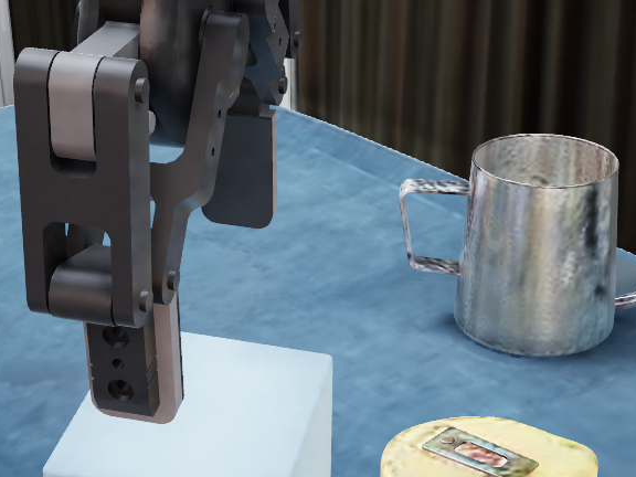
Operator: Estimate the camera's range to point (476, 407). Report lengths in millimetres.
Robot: Depth: 541 millimeters.
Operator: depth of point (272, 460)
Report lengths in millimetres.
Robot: Depth: 379 millimeters.
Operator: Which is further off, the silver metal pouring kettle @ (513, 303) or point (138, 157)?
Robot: The silver metal pouring kettle @ (513, 303), it's more distant.
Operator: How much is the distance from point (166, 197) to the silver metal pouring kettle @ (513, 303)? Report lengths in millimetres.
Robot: Around 287 millimeters.
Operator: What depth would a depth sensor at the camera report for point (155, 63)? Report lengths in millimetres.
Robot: Close to 294 millimeters.
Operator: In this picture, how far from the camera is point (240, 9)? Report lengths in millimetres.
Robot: Roughly 337 millimeters from the viewpoint.
